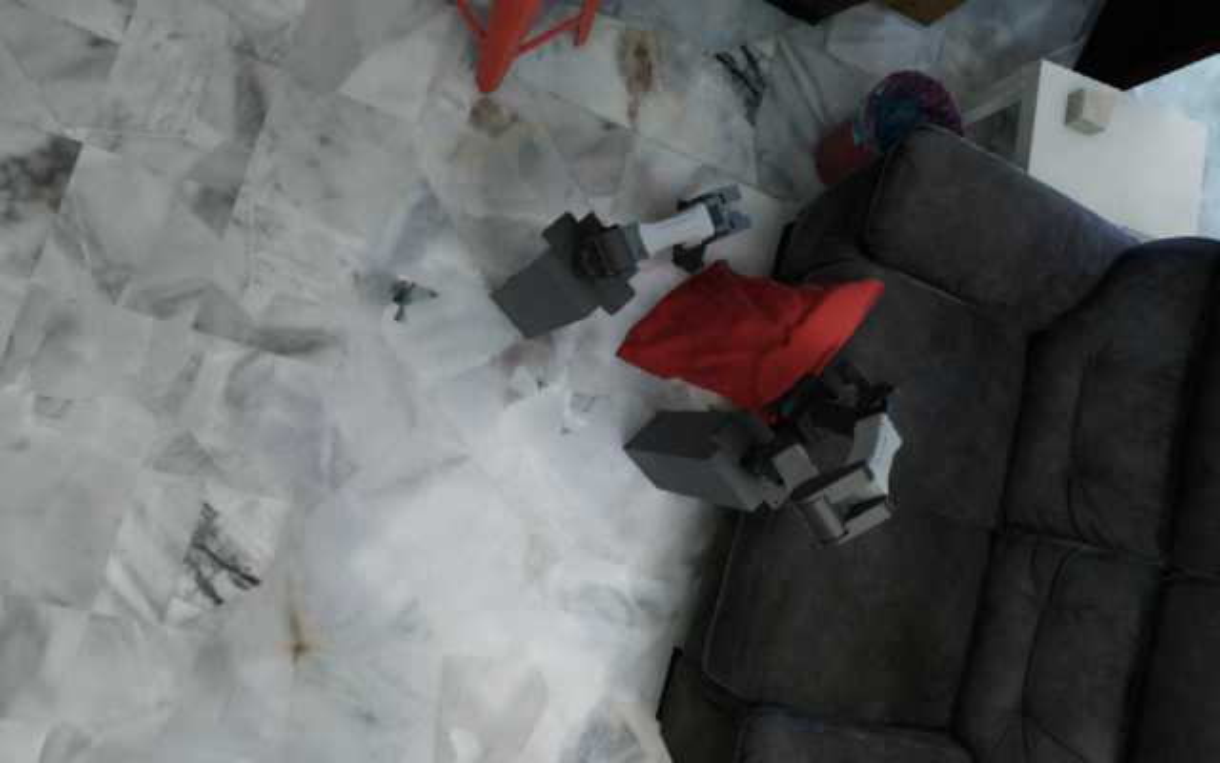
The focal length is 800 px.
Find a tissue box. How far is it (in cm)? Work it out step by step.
Position in the image: (1085, 117)
Edge pixels: (1065, 107), (1110, 116)
Size in the image = √((1110 - 1065)² + (116 - 107)²) = 46 px
Real size ≈ 10.3 cm
Depth = focal length · real size / size in the image = 800 · 10.3 / 46 = 179.1 cm
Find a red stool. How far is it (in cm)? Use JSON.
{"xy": [496, 58], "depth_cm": 177.5}
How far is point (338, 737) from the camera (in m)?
1.774
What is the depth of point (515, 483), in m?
1.919
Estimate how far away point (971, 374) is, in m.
1.772
